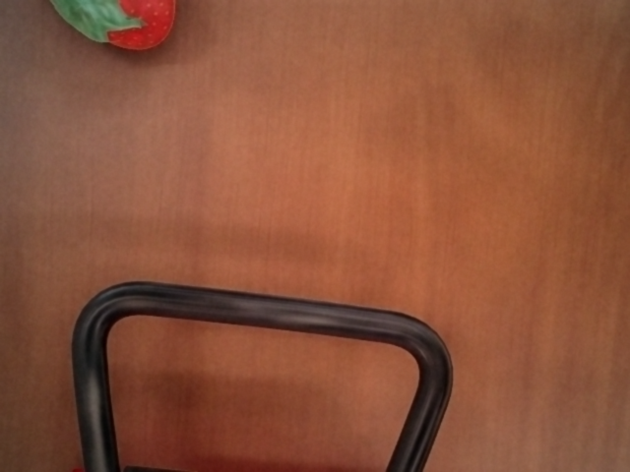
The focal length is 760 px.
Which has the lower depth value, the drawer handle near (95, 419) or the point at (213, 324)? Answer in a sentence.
Measured from the camera, the closer of the drawer handle near (95, 419) and the point at (213, 324) is the drawer handle near (95, 419).
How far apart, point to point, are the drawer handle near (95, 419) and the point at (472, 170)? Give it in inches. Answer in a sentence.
As the crow flies, the drawer handle near (95, 419) to the point at (472, 170) is 5.4 inches.
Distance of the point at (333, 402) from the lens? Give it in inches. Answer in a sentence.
The distance from the camera to the point at (333, 402) is 9.6 inches.
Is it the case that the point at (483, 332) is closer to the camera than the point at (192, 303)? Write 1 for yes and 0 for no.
0
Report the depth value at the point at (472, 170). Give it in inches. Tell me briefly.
The depth at the point at (472, 170) is 9.7 inches.
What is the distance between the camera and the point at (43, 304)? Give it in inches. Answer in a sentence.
The point at (43, 304) has a depth from the camera of 9.4 inches.
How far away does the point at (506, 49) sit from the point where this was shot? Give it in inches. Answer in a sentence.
The camera is separated from the point at (506, 49) by 9.7 inches.
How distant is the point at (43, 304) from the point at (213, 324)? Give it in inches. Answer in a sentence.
The 3D distance between the point at (213, 324) and the point at (43, 304) comes to 2.1 inches.
